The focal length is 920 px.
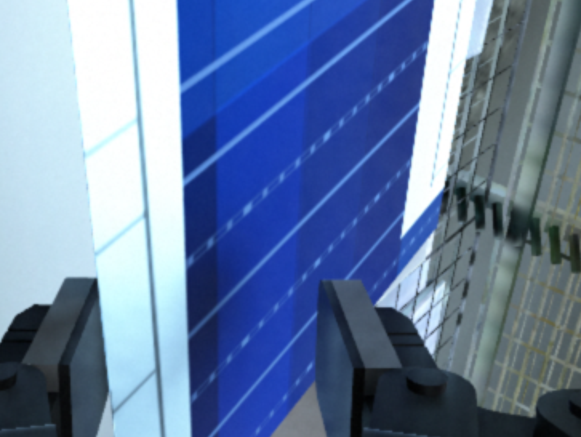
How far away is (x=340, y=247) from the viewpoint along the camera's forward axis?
0.752ft

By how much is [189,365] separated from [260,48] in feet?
0.204

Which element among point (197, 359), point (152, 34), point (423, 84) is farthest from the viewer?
point (423, 84)

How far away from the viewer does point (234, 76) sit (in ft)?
0.505

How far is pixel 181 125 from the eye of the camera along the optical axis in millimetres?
144

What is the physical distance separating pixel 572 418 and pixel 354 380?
0.090 ft

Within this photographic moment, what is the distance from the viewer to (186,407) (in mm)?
182

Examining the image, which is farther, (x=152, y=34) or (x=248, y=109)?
(x=248, y=109)

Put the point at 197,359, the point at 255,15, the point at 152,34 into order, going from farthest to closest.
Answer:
the point at 197,359 → the point at 255,15 → the point at 152,34

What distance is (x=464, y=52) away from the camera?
26.5 cm

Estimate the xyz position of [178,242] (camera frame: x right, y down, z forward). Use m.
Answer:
(-0.019, 0.004, 0.156)

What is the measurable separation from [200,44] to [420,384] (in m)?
0.062

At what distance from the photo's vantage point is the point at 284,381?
0.744 feet

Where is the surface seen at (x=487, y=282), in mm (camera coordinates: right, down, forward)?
(281, 92, 1360)

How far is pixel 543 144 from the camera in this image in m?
1.181

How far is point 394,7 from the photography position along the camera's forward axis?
0.207 metres

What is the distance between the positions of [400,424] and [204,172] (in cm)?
6.4

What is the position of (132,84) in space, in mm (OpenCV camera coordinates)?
(-22, -19, 129)

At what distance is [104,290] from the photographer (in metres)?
0.141

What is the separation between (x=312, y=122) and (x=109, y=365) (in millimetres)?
68

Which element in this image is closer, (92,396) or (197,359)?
(92,396)

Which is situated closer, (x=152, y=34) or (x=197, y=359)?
(x=152, y=34)
